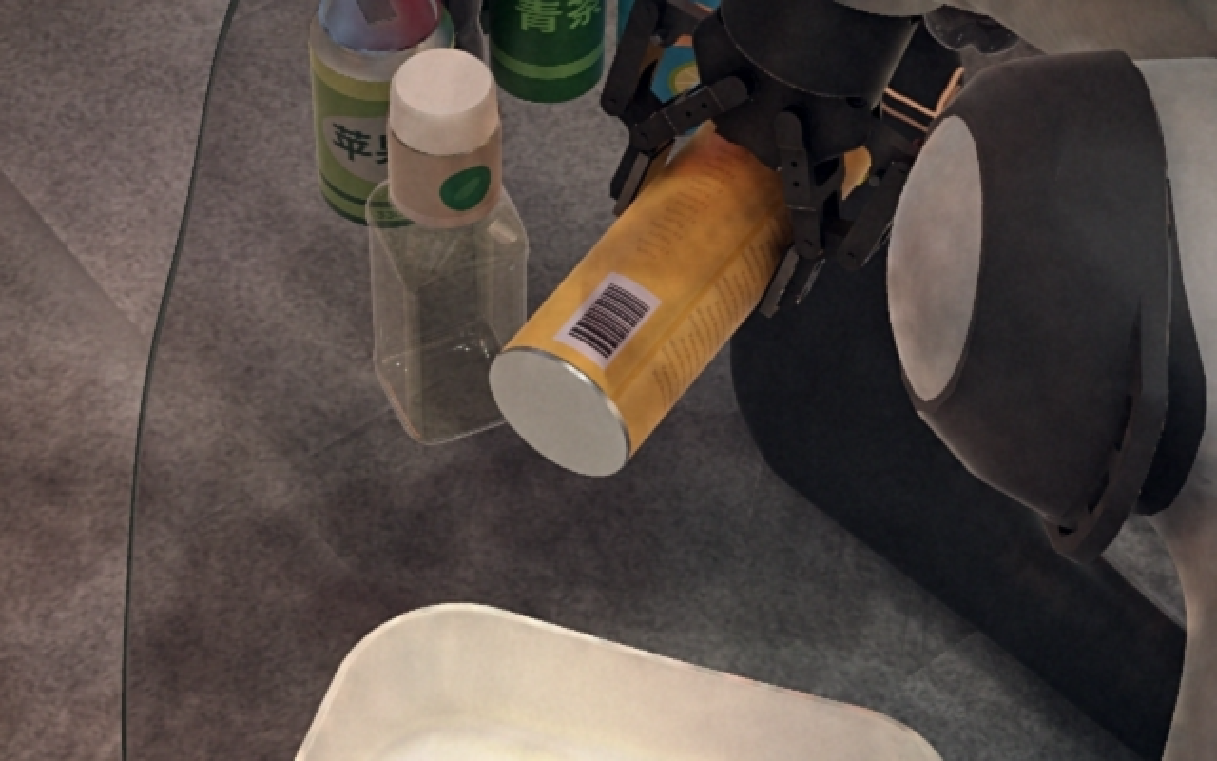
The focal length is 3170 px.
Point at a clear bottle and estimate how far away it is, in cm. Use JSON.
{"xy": [442, 326], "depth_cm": 136.2}
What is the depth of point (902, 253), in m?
0.73
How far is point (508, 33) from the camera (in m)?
1.53
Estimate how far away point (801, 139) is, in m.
1.27
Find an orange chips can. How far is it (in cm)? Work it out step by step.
Location: (715, 238)
Opposite edges: (589, 253), (713, 355)
Span in pixels = √((713 − 589)² + (355 − 253)²) = 161 px
Actual span ≈ 6.6 cm
Distance = focal length × actual span ÷ span in pixels = 3170 × 6.6 ÷ 161 = 130.0 cm
